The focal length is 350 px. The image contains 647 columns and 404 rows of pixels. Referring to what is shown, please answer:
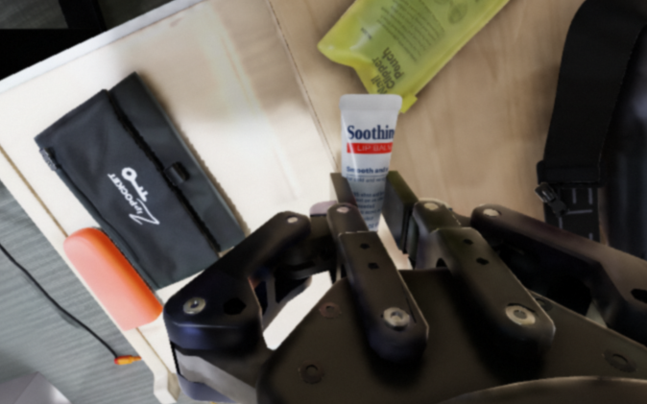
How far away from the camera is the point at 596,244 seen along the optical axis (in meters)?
0.109

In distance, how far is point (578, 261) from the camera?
0.105 metres

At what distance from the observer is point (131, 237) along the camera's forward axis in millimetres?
292

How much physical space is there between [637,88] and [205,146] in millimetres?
270

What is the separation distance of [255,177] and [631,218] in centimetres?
25.0

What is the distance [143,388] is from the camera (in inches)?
56.14

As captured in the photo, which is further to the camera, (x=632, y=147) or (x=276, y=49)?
(x=276, y=49)

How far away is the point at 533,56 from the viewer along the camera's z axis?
0.202m

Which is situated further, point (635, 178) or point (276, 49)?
point (276, 49)

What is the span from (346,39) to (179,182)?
18.1 cm

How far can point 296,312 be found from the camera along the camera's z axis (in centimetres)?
37.1

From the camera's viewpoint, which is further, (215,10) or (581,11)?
(215,10)

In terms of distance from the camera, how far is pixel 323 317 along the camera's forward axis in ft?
0.275

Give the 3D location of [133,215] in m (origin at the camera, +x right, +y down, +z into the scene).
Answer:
(-0.165, 0.011, 0.285)

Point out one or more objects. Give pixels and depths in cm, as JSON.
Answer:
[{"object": "white tube", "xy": [362, 130], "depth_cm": 15.4}, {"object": "yellow green translucent packet", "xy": [413, 35], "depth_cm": 17.3}, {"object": "black pouch", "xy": [146, 209], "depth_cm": 28.5}, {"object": "black strap", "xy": [602, 104], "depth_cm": 18.7}, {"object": "red case", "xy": [124, 301], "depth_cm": 32.6}]

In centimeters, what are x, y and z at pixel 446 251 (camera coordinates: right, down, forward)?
(3.2, 1.3, 9.9)

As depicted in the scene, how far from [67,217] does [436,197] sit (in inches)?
12.53

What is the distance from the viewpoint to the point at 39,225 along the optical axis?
30.1cm
